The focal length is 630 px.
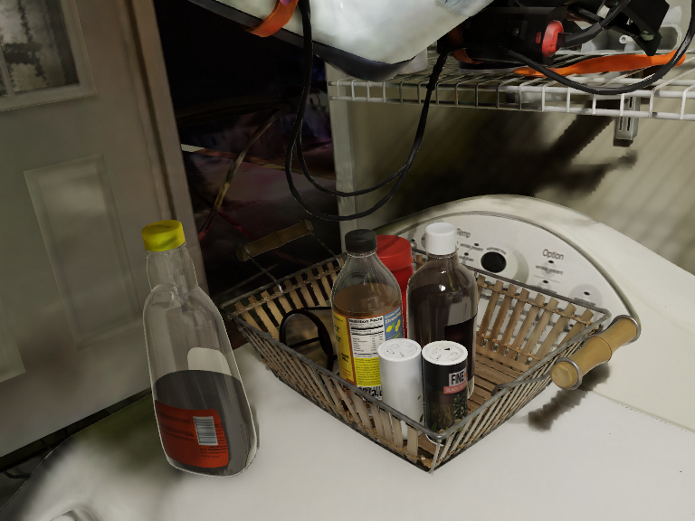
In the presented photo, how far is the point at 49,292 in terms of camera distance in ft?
5.782

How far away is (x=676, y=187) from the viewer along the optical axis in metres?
0.876

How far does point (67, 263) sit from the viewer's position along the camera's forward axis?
1.777 metres

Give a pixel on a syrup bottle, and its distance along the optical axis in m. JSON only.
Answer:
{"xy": [202, 402], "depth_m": 0.563}

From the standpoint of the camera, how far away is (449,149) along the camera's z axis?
110.9 centimetres

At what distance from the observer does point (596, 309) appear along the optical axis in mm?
625

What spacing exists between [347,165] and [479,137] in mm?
310

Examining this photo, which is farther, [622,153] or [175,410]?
[622,153]

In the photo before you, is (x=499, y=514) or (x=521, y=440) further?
(x=521, y=440)

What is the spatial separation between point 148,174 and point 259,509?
1.484 meters

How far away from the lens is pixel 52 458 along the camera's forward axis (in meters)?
0.653

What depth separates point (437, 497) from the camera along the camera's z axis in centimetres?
55.2

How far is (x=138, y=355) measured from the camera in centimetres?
199.0

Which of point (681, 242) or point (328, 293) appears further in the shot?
point (681, 242)

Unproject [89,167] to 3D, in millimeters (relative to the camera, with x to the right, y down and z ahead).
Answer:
(-716, -257, 1753)

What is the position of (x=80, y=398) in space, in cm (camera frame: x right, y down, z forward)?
(-80.0, 41.4, 189.8)

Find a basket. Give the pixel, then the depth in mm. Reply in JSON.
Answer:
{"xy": [557, 371], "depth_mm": 464}

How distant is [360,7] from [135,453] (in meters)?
0.477

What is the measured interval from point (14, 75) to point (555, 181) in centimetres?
134.2
